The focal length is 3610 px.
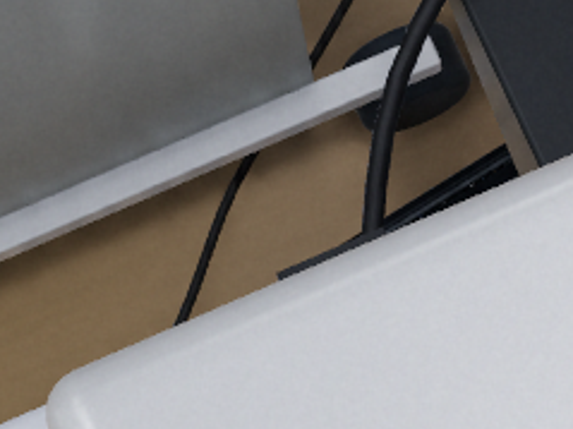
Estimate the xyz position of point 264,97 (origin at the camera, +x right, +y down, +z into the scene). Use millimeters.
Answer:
(-11, -61, 1869)

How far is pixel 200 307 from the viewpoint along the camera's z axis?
76.64 inches

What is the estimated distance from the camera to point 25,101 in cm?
172.3

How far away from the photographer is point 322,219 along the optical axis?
1.96 meters

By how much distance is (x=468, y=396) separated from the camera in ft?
1.94

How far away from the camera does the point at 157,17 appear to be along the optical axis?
169.1 cm

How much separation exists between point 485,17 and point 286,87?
76.8cm

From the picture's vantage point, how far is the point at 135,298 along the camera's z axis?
195.1 centimetres

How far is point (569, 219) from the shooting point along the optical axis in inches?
23.59

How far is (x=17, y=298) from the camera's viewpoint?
1.96 metres

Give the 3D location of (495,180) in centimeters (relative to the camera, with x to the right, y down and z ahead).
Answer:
(10.8, -1.7, 187.4)

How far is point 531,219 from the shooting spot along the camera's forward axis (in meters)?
0.60

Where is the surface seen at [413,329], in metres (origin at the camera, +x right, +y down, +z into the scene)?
(0.021, 0.019, 0.596)
